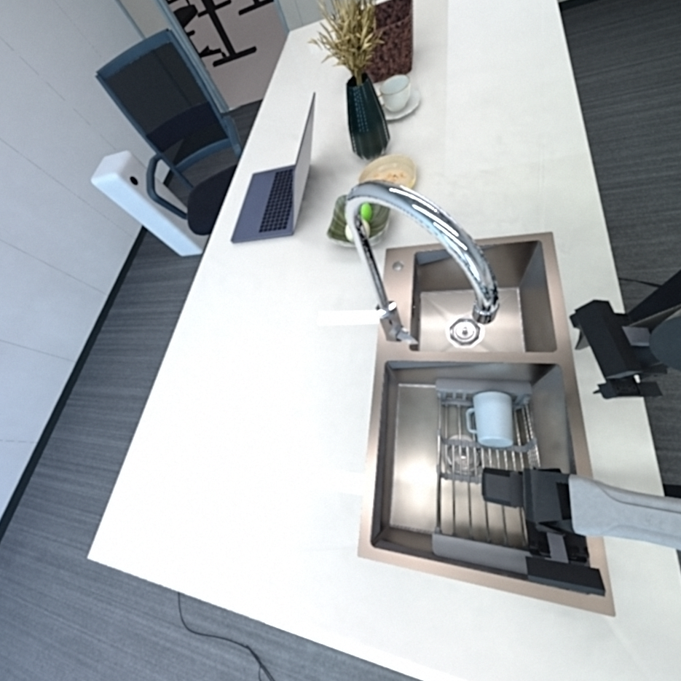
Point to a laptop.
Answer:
[277, 186]

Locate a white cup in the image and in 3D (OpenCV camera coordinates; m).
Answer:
(393, 92), at (0.198, -0.898, 1.053)

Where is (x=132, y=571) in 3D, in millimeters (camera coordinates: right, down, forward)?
(-492, 551, 677)

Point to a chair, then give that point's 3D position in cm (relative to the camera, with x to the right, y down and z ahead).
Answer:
(209, 227), at (-77.4, -66.8, 175.6)

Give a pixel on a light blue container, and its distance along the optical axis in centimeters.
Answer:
(488, 419), 64.8 centimeters

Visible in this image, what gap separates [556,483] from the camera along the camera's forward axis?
347 mm

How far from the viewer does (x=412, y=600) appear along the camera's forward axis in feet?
1.587

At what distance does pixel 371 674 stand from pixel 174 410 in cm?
125.5

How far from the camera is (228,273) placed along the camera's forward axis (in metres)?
0.994

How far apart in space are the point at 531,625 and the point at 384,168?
1.158 m

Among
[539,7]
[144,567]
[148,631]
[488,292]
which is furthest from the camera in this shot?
[148,631]

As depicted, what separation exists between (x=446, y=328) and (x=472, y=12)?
1.320m

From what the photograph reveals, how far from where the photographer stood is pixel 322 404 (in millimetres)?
691

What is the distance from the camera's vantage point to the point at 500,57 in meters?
0.993

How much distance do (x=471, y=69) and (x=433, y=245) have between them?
30.44 inches

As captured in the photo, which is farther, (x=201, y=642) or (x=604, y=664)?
(x=201, y=642)

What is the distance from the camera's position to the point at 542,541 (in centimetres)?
44.0

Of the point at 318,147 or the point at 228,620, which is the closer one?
the point at 318,147

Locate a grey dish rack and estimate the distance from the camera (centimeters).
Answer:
[468, 553], 51.4 centimeters

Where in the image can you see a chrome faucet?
(470, 257)

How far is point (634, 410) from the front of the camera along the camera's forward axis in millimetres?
488

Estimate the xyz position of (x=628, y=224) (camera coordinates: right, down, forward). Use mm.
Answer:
(1481, -589, 1400)

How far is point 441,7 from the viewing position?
124.2cm
